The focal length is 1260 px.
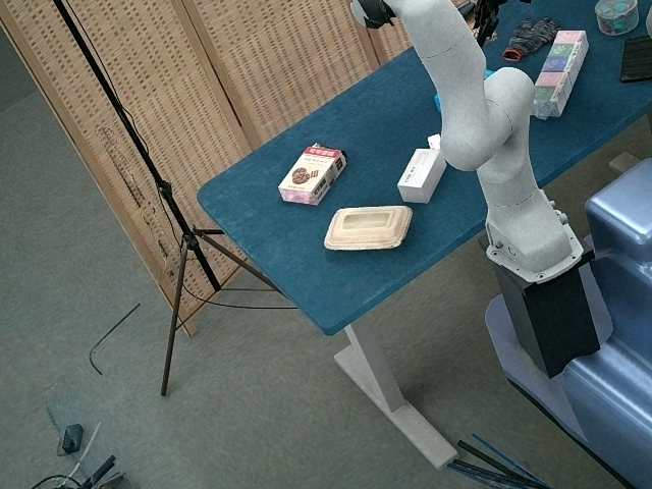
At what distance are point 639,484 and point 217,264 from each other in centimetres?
162.9

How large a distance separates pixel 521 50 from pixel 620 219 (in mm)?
726

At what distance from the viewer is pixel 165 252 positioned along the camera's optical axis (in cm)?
385.3

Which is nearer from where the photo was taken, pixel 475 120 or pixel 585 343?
pixel 475 120

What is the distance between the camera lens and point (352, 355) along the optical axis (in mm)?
3697

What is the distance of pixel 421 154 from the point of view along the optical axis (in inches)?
118.10

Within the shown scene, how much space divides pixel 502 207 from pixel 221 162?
1.469 meters

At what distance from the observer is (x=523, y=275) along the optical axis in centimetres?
264.2

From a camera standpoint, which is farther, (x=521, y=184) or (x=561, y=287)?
(x=561, y=287)

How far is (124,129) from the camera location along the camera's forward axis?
142.10 inches

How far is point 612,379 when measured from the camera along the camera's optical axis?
9.318ft

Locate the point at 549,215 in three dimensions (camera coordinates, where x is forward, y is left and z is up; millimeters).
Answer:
(2628, -466, 60)

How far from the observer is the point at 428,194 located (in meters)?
2.947

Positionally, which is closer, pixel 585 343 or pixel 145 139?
pixel 585 343

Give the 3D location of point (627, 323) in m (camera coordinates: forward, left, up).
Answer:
(2.861, -0.683, -0.179)

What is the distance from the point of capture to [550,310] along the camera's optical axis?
9.161 feet

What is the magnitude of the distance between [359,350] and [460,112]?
107.6 cm

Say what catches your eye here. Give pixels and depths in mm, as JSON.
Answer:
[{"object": "gray knitted glove", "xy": [544, 32], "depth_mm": 3252}, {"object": "light stand", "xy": [191, 243], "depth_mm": 3760}, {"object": "white rectangular box", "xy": [426, 180], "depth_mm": 2934}]
